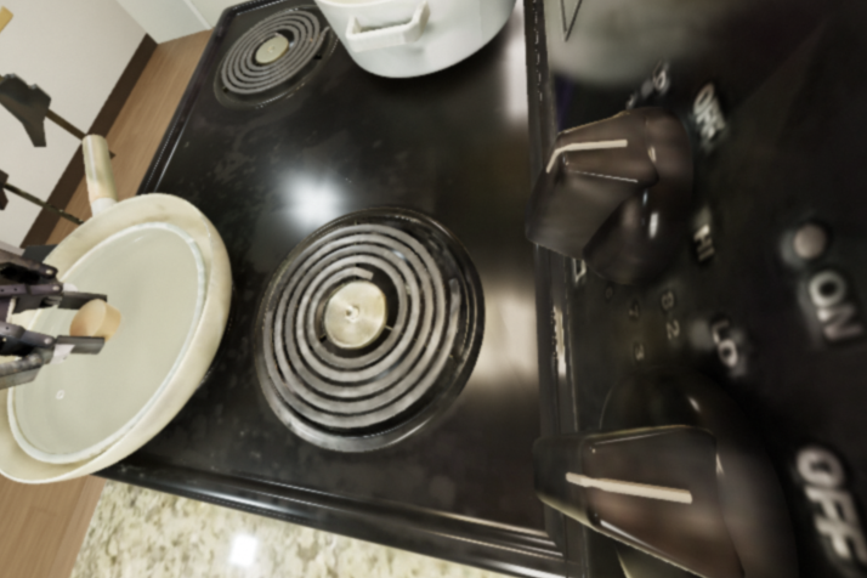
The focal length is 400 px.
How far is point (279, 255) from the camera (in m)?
0.439
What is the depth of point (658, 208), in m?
0.094
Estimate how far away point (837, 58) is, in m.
0.060
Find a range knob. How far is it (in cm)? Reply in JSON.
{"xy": [599, 193], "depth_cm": 10.2}
